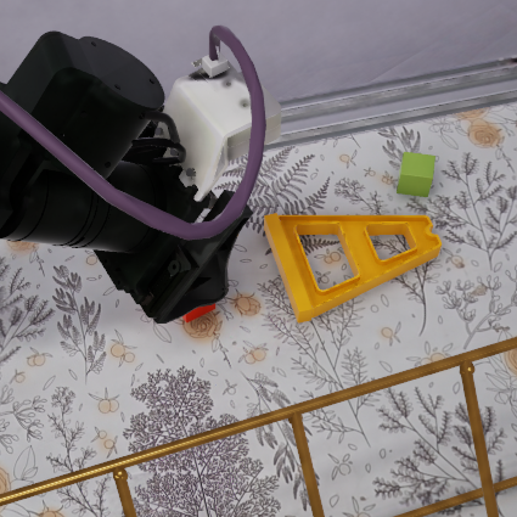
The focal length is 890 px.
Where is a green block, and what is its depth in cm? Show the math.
Pixel: (419, 175)
Endpoints: (413, 195), (418, 153)
Size in the image = √((418 − 413)² + (195 − 153)²) = 42 px
Actual size ≈ 3.5 cm
Distance = focal length × actual size / size in the image = 890 × 3.5 / 42 = 74.2 cm
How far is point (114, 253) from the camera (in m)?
0.59
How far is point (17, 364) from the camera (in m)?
0.68
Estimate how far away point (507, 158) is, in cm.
75.7
